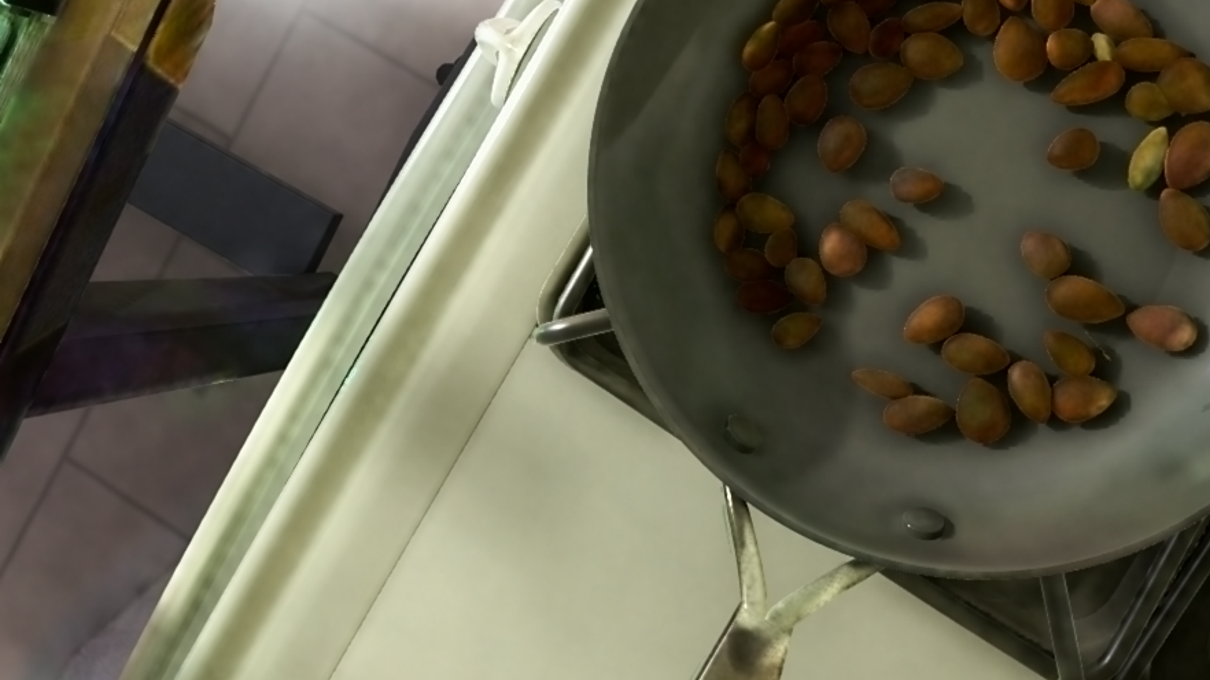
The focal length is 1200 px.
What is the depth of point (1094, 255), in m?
0.351
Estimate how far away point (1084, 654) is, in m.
0.384
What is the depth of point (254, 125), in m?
1.419
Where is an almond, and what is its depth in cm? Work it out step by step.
Location: (1192, 236)
Opposite edges: (1160, 198), (1207, 244)
Size in pixels = √((1207 - 1160)² + (244 - 198)²) = 66 px
Real size ≈ 1.8 cm
Depth = focal length · real size / size in pixels = 1200 · 1.8 / 66 = 32.7 cm
